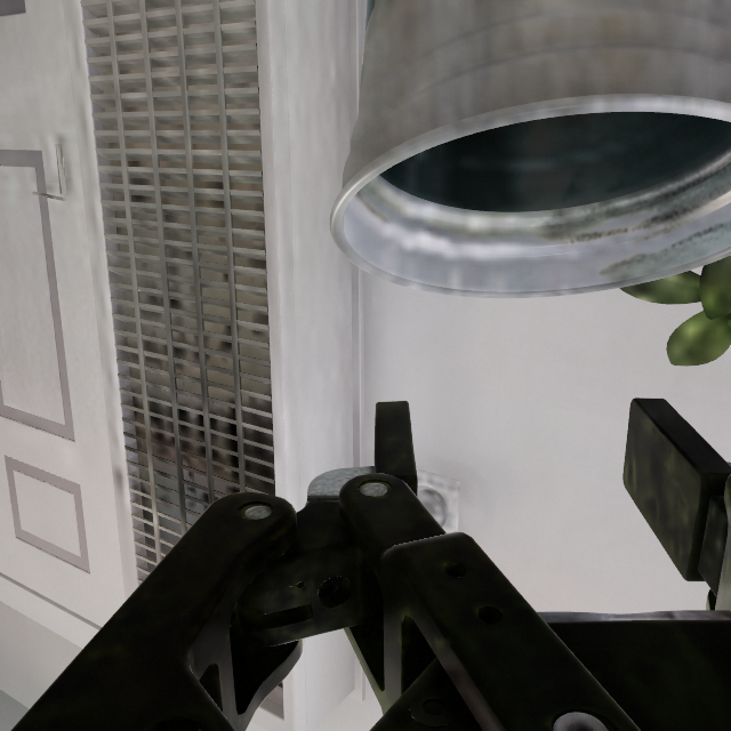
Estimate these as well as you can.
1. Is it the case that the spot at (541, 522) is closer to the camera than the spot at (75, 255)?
yes
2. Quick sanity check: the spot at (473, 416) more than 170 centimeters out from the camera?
no
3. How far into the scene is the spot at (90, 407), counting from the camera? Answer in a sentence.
The spot at (90, 407) is at a depth of 158 centimeters.
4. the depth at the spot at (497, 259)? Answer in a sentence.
In this image, the depth of the spot at (497, 259) is roughly 21 centimeters.
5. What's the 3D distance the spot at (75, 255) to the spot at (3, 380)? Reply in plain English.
Straight-line distance, the spot at (75, 255) to the spot at (3, 380): 44 centimeters.
